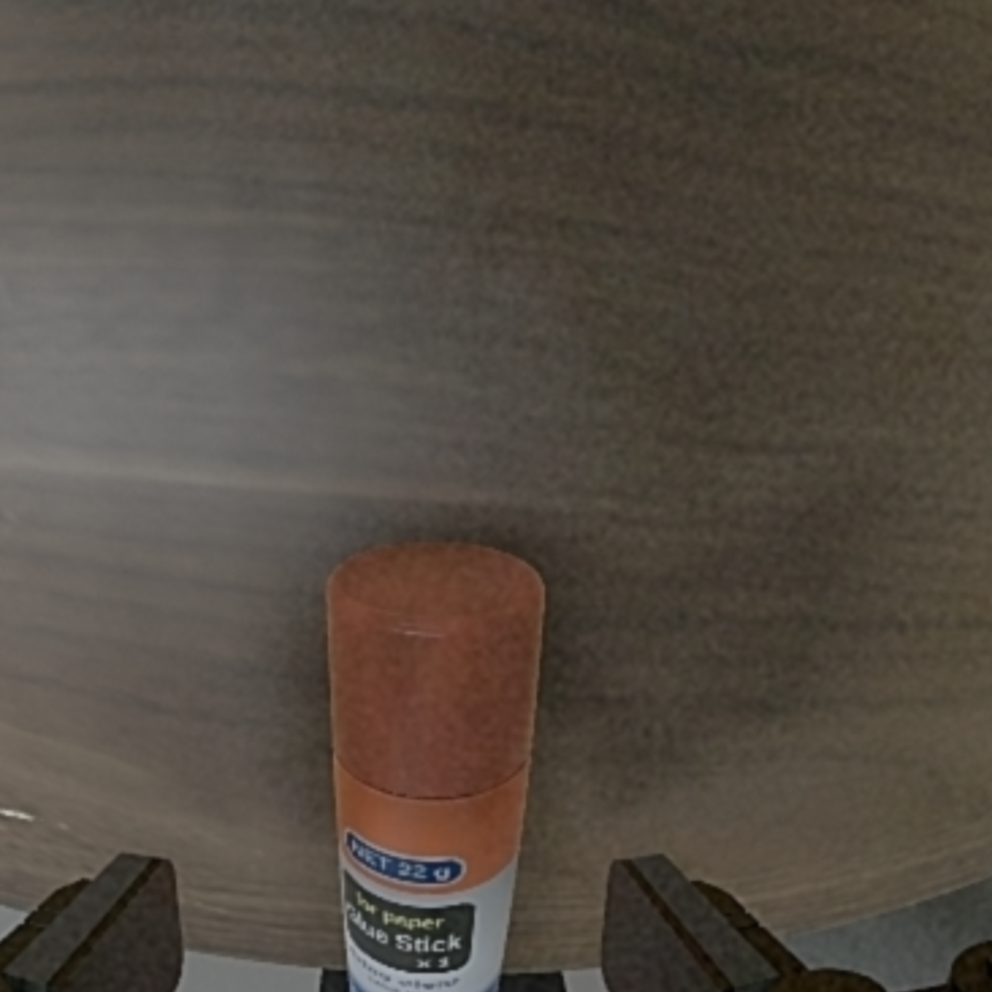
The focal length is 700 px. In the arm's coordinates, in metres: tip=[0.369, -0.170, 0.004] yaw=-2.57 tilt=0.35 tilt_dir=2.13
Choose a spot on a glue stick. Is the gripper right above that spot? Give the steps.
Glue stick: at (429, 955)
Going straight down, the gripper lands at: (390, 915)
Error right in the picture ≈ 0.006 m
Error up in the picture ≈ -0.010 m
Picture right, in the arm's axes = (cos(yaw), sin(yaw)) = (cos(-2.57), sin(-2.57)) = (-0.841, -0.541)
Picture up, in the arm's axes = (-sin(yaw), cos(yaw)) = (0.541, -0.841)
Move = error right × picture right + error up × picture up = 0.006 × (-0.841, -0.541) + (-0.010) × (0.541, -0.841) = (-0.010, 0.005) m
Target = tip + move = (0.369, -0.170) + (-0.010, 0.005) = (0.359, -0.165) m
Distance to move = √((-0.010)² + 0.005²) = 0.011 m
Lined up (within 0.02 m)? 0.011 < 0.02, so yes
